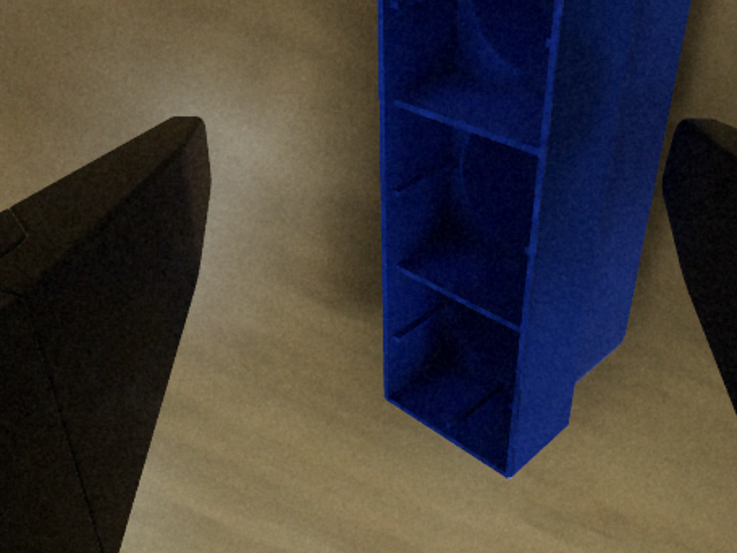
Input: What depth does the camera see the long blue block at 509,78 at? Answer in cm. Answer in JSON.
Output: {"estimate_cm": 13.4}
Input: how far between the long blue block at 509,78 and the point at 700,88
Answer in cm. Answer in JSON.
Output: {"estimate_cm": 4.1}
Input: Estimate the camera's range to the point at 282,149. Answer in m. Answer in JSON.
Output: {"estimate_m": 0.167}
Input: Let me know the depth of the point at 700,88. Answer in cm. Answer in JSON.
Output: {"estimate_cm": 15.1}
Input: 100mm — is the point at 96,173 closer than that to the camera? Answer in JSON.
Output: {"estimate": true}
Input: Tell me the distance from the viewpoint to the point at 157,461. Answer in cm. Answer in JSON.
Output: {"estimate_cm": 22.5}
